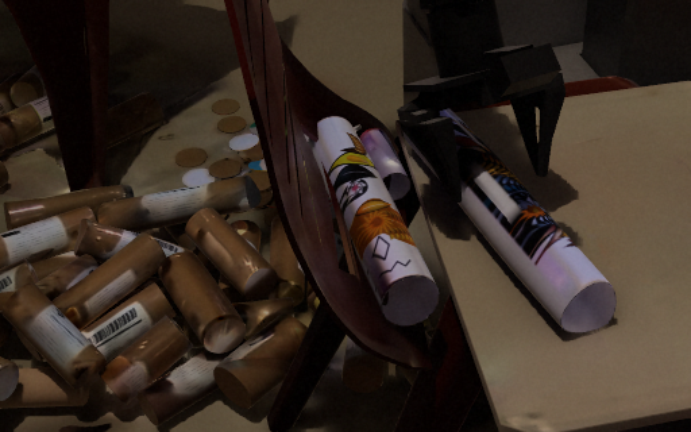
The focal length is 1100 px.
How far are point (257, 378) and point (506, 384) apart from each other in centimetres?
56.3

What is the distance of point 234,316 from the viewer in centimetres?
134.1

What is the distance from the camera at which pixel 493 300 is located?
34.23 inches

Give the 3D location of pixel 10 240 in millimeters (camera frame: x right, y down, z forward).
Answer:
(-451, 34, 1484)

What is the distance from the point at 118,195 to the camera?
1.606 meters

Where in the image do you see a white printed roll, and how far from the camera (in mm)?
(567, 277), 822 mm

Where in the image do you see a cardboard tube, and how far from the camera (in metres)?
[74,369], 1.293 metres

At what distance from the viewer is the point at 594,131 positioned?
104.4cm

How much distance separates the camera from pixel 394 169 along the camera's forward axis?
995 millimetres

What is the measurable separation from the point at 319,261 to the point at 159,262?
27.51 inches

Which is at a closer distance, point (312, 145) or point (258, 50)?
point (258, 50)

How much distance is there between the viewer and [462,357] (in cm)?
89.9

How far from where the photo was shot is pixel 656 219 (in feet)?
3.080

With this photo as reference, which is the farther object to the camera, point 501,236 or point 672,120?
point 672,120

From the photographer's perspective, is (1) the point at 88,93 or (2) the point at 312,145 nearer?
(2) the point at 312,145

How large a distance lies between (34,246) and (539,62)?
90.2 cm

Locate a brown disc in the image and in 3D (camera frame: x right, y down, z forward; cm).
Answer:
(213, 170), at (-20.8, -7.1, 174.2)

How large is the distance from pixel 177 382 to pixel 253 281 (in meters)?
0.168

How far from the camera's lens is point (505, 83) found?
808 mm

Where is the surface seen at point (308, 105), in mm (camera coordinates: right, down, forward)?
(-35, -103, 1029)
